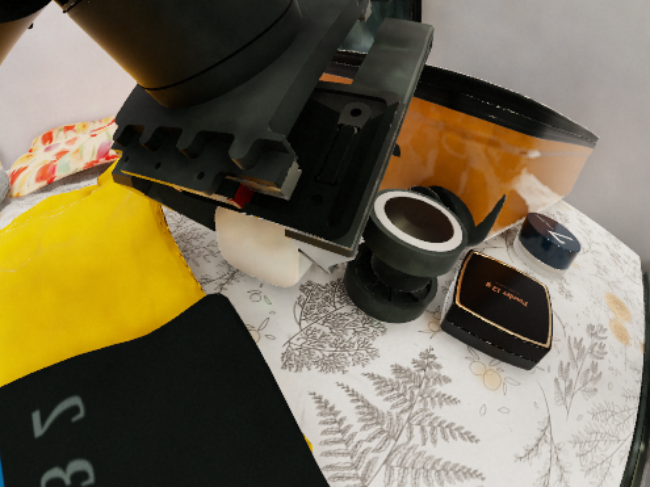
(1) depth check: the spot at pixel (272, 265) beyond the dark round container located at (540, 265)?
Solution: No
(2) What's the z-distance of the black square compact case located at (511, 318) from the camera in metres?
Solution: ~0.132 m
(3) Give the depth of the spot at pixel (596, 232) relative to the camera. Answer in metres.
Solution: ~0.304 m
